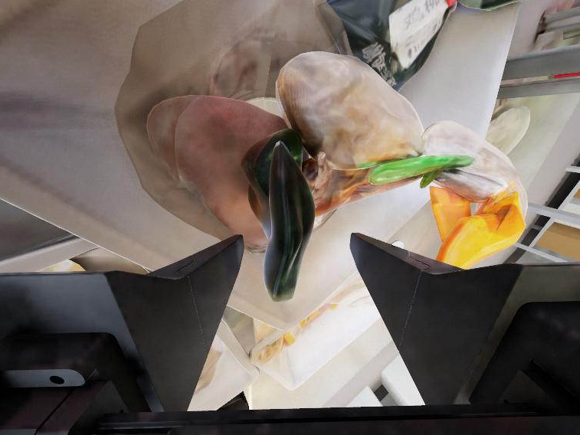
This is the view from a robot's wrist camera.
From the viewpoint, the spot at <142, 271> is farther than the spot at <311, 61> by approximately 109 millimetres.
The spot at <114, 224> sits 125 millimetres from the camera.
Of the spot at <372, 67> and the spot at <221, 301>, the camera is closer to the spot at <221, 301>.
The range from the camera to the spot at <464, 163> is 178 millimetres.
